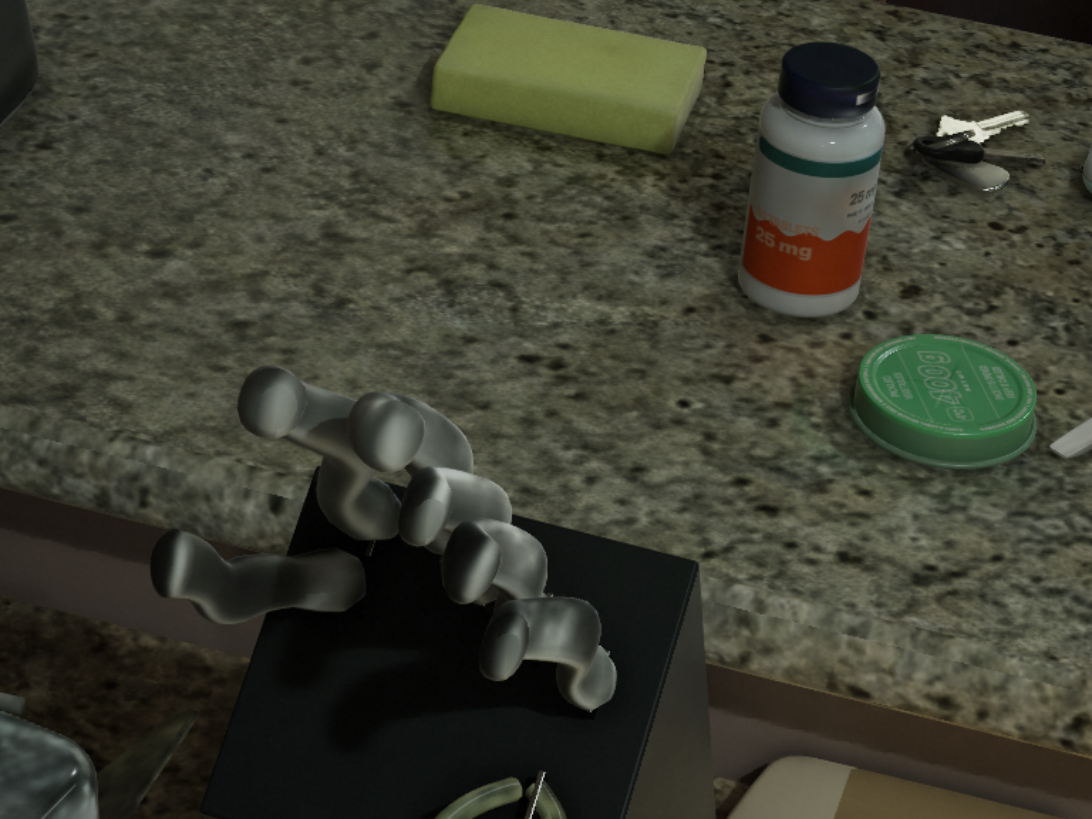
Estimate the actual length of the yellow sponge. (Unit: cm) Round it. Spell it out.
Twelve centimetres
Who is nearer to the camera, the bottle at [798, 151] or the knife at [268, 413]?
The knife
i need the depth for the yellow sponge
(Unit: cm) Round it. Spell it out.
One hundred thirty-six centimetres
